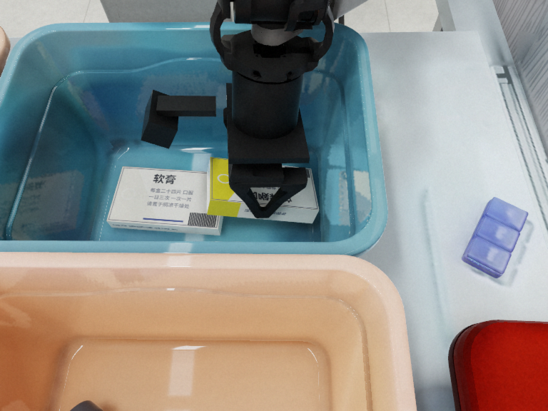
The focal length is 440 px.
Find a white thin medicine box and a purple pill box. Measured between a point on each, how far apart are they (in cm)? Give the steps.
White thin medicine box: at (170, 190), depth ≈ 48.8 cm
Purple pill box: at (481, 255), depth ≈ 44.7 cm
Difference in the image plane ≈ 33.4 cm
Depth difference = 48.8 - 44.7 = 4.1 cm
Total distance = √(difference in the image plane² + depth difference²) = √(33.4² + 4.1²) = 33.7 cm
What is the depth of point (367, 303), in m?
0.30
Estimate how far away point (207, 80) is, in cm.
44.7
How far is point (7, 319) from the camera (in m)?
0.35
